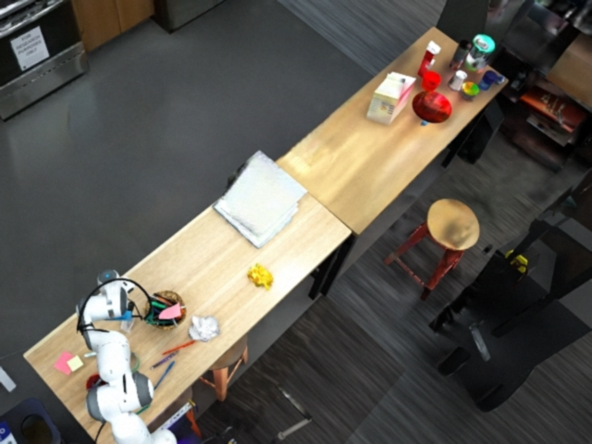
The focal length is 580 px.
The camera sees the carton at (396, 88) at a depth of 10.2 feet.
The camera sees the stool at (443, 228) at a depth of 11.0 feet.
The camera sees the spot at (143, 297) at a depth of 8.7 feet.
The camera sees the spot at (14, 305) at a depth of 11.6 feet.
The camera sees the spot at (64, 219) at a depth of 12.6 feet.
